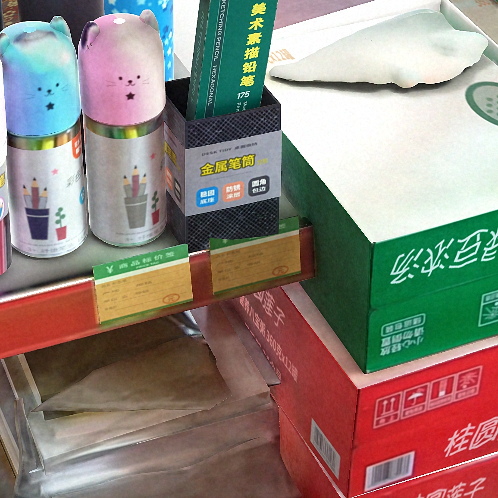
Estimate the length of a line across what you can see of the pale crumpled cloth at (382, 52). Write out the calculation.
Physical size ≈ 17.2 cm
Endpoints: (269, 72), (484, 36)
Size in the image = √((484 - 269)² + (72 - 36)²) = 218 px
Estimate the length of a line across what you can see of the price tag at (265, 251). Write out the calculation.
Physical size ≈ 7.0 cm
Endpoints: (211, 266), (299, 243)
Size in the image = √((299 - 211)² + (266 - 243)²) = 91 px
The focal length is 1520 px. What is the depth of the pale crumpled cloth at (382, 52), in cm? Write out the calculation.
Depth = focal length · physical size / size in the image = 1520 · 17.2 / 218 = 119.9 cm
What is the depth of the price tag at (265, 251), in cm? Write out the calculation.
Depth = focal length · physical size / size in the image = 1520 · 7.0 / 91 = 116.9 cm
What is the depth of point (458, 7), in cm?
127.4
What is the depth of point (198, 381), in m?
1.152
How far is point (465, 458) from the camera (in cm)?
120.0
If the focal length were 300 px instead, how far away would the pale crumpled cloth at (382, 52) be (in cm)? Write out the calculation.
Depth = focal length · physical size / size in the image = 300 · 17.2 / 218 = 23.7 cm
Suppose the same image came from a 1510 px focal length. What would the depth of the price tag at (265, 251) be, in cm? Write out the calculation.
Depth = focal length · physical size / size in the image = 1510 · 7.0 / 91 = 116.2 cm
